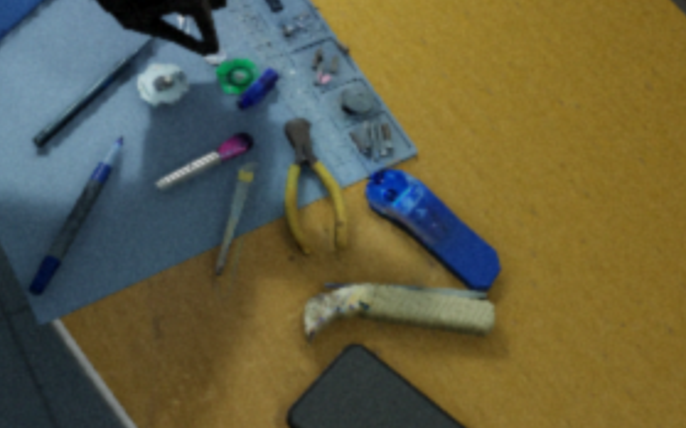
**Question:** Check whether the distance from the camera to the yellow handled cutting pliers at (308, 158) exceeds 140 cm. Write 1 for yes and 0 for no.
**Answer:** 0

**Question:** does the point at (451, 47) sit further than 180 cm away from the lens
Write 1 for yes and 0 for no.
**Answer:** 0

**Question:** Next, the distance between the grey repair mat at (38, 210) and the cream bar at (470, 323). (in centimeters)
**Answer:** 32.2 cm.

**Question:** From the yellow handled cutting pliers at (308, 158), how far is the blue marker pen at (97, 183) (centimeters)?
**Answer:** 15.9 cm.

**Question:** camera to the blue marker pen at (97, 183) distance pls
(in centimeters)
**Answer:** 75.6 cm.

